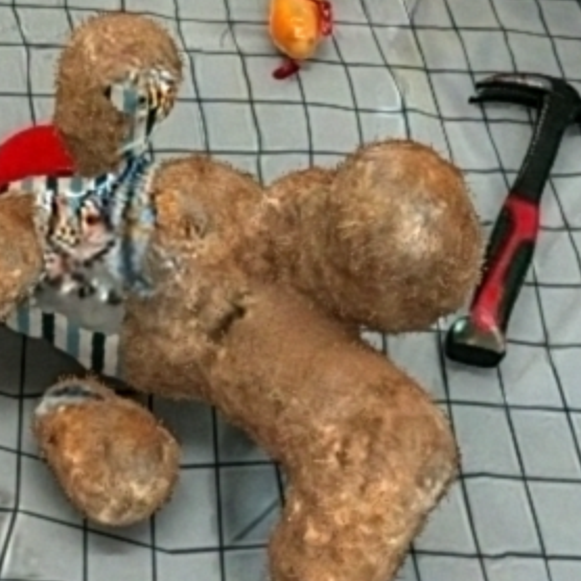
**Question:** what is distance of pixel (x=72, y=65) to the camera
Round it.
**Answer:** 63 centimeters.

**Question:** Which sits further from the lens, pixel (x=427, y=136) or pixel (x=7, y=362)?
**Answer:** Pixel (x=427, y=136).

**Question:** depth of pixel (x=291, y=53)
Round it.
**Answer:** 87 centimeters.

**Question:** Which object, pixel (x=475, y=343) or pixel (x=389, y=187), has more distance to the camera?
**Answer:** Pixel (x=475, y=343).

